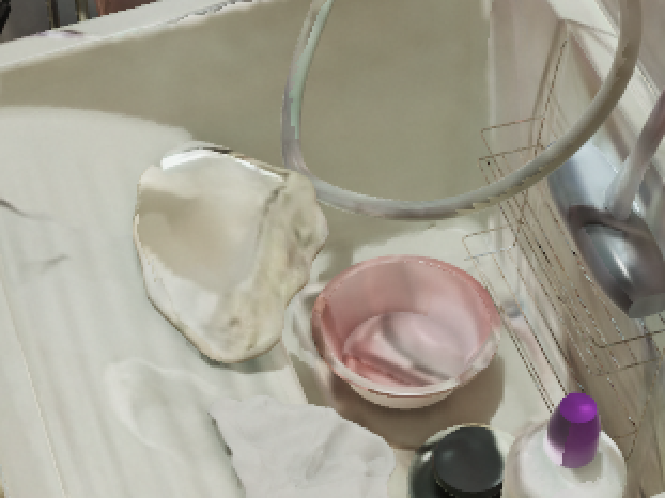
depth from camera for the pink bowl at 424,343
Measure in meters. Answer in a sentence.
From the lens, the pink bowl at 424,343 is about 1.49 m away.

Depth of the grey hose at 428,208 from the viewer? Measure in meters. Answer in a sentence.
In this image, the depth of the grey hose at 428,208 is roughly 1.31 m.

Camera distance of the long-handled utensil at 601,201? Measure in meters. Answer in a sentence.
The distance from the camera to the long-handled utensil at 601,201 is 1.26 m.

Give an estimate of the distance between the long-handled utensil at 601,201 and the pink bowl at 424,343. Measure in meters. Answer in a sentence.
A string stretched from the long-handled utensil at 601,201 to the pink bowl at 424,343 would measure 0.28 m.

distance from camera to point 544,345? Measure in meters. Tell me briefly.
From the lens, point 544,345 is about 1.49 m away.

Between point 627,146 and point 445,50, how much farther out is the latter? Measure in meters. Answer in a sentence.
In this image, point 445,50 is behind point 627,146 by roughly 0.19 m.

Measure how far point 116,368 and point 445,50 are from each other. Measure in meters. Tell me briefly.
From point 116,368 to point 445,50 it is 0.41 m.

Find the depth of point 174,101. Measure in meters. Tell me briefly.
Point 174,101 appears at a camera distance of 1.41 m.

